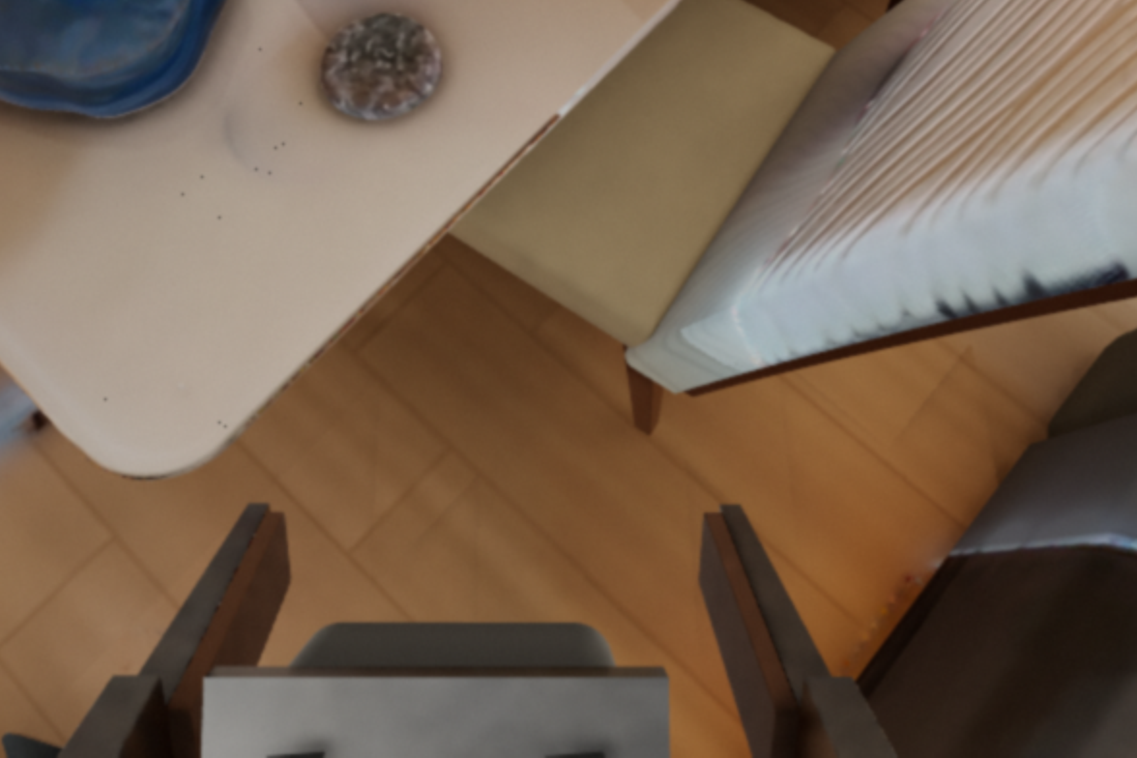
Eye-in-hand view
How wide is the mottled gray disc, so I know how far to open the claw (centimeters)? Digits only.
7

